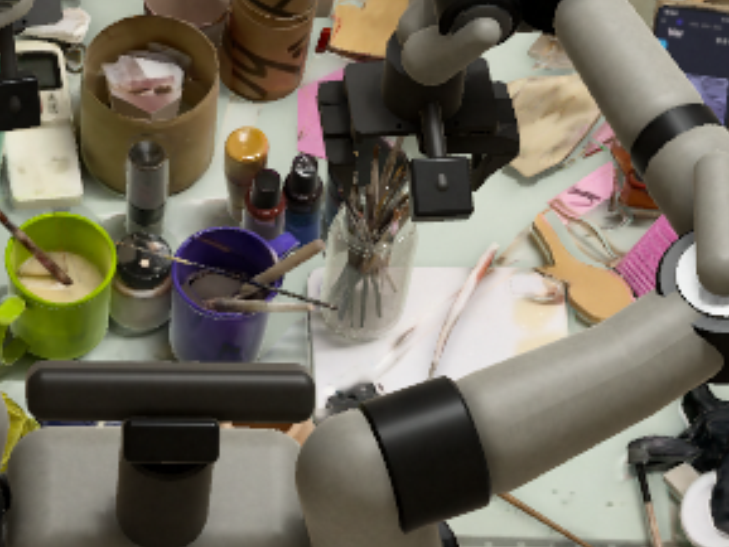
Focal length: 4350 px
**Question:** 1.8m: is the point at (336,117) farther than that from the camera?
**Answer:** Yes.

**Question:** how far is it the point at (268,402) to the point at (162,162)
**Answer:** 0.79m.

**Question:** Need to know if the point at (392,523) is further from the camera than the point at (162,162).
**Answer:** No.

**Question:** i need the depth for the point at (256,507)
**Answer:** 2.80m.

**Question:** how far away is the point at (339,339) from the camera in this shot
**Answer:** 3.48m.

**Question:** How far is the point at (647,36) from where the picture was taken?
**Answer:** 2.90m.

**Question:** Find the distance between the point at (268,402) and the camera.
**Answer:** 2.69m.

